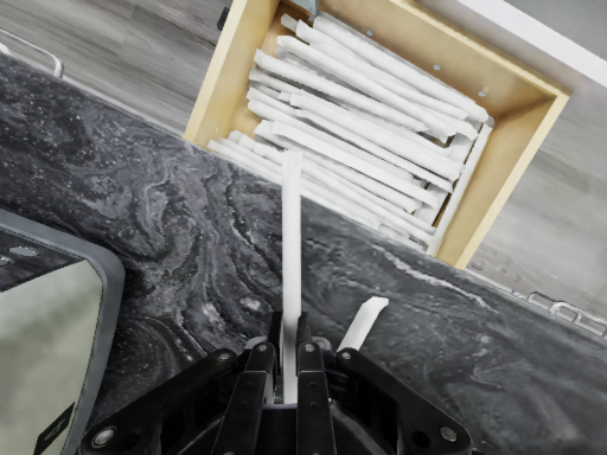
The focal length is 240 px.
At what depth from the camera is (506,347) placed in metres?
0.222

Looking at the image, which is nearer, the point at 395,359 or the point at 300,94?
the point at 395,359

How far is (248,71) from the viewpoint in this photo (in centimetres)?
31.0

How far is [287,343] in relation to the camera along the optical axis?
0.161 metres

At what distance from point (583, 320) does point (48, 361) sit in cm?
185.6

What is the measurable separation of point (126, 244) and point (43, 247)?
4.7cm

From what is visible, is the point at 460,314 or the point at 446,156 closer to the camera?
the point at 460,314

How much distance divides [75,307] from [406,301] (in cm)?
24.6

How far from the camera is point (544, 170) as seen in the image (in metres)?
1.042

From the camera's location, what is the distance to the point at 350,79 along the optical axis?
0.934ft

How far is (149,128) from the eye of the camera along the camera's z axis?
0.187 metres

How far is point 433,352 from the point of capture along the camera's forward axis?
0.730 feet

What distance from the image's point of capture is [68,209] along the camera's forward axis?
0.197m

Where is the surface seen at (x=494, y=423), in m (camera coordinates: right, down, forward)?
(0.187, 0.191, 0.237)

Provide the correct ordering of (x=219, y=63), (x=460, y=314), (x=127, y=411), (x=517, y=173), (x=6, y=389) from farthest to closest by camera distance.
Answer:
(x=517, y=173), (x=219, y=63), (x=460, y=314), (x=6, y=389), (x=127, y=411)

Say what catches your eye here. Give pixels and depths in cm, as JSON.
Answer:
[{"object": "wrapped straw", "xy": [294, 288], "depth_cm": 15.5}]

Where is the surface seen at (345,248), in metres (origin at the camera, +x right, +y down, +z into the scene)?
(0.036, 0.018, 0.205)

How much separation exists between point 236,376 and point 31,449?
176mm
